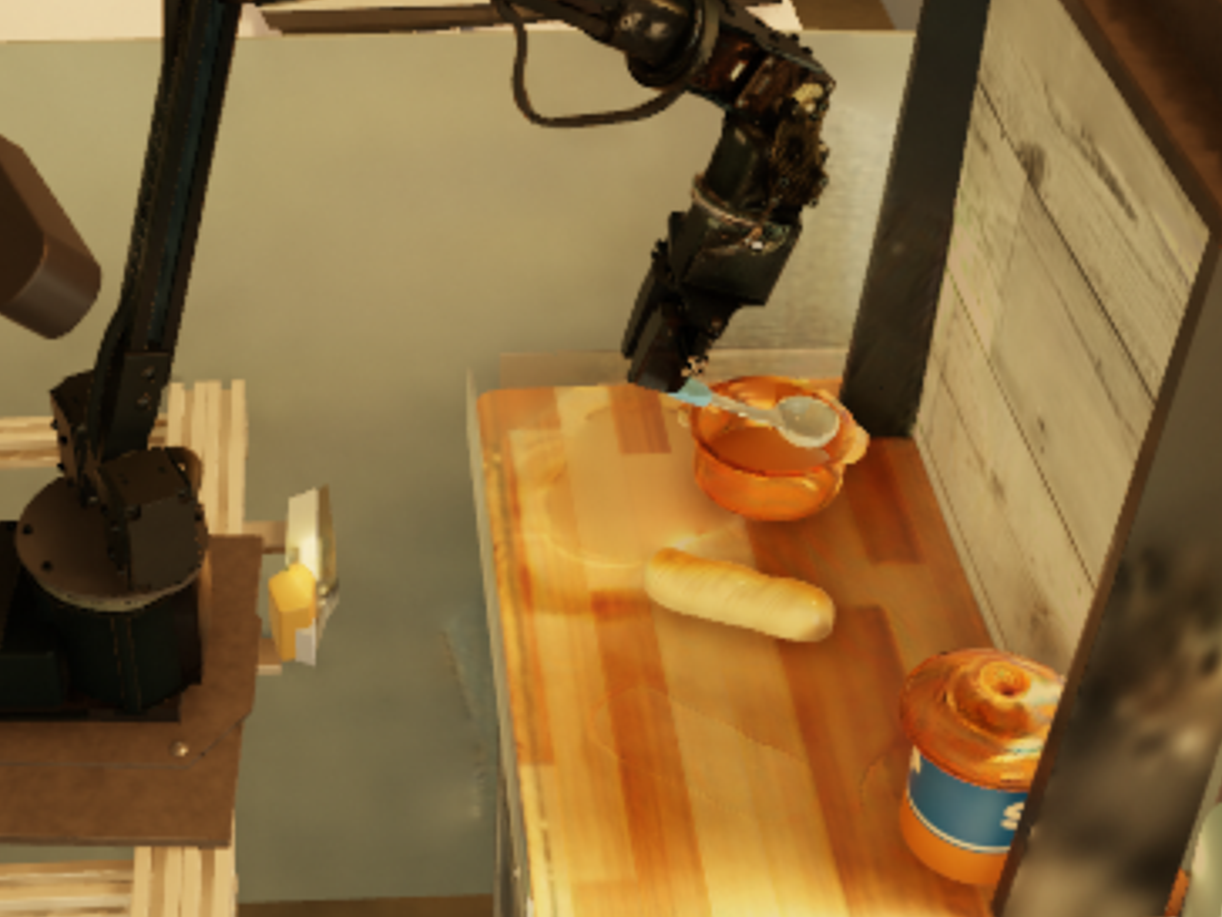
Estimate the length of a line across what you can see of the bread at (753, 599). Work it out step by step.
True size ~ 9.8 cm
Opposite edges: (641, 571), (831, 619)
Size in pixels = sqrt((831 - 641)**2 + (619 - 571)**2) = 196 px
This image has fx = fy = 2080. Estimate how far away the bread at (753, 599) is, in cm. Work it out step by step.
Distance = focal length * true size / size in pixels = 2080 * 9.8 / 196 = 104.0 cm
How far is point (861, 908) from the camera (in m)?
0.913
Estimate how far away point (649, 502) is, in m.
1.133
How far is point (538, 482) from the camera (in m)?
1.146
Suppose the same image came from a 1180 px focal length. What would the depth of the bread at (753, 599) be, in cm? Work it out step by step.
Distance = focal length * true size / size in pixels = 1180 * 9.8 / 196 = 59.0 cm
